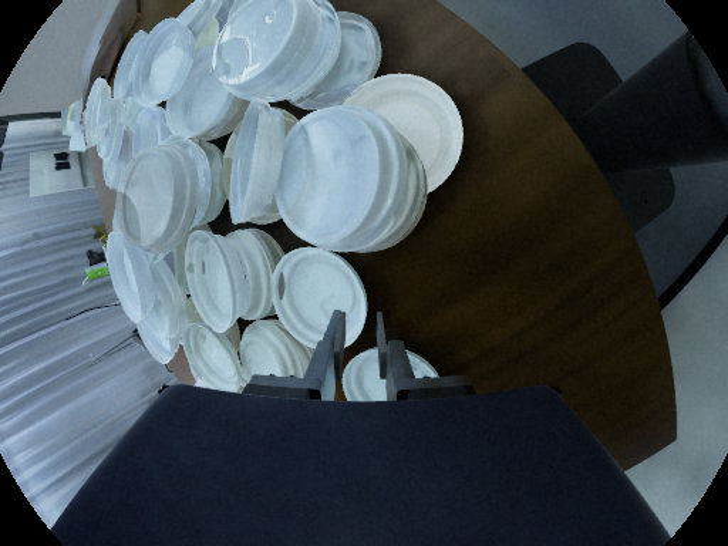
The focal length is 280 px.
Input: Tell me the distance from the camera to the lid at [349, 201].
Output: Relative to the camera, the lid at [349, 201] sits at a depth of 13.9 cm.
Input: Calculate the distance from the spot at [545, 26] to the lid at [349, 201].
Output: The spot at [545, 26] and the lid at [349, 201] sit about 147.0 cm from each other.
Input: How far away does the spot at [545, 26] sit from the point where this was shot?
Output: Seen from the camera, the spot at [545, 26] lies at a depth of 71.2 cm.
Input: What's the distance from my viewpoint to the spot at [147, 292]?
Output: From where the picture was taken, the spot at [147, 292] is about 19.3 cm away.
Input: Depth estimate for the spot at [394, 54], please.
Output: Relative to the camera, the spot at [394, 54] sits at a depth of 14.9 cm.
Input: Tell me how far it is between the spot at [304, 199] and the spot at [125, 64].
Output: A straight line from the spot at [304, 199] to the spot at [125, 64] would be 34.6 cm long.
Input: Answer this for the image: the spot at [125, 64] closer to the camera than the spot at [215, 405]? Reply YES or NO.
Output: NO
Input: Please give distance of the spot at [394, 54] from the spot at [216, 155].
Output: The estimated distance from the spot at [216, 155] to the spot at [394, 54] is 16.5 cm.
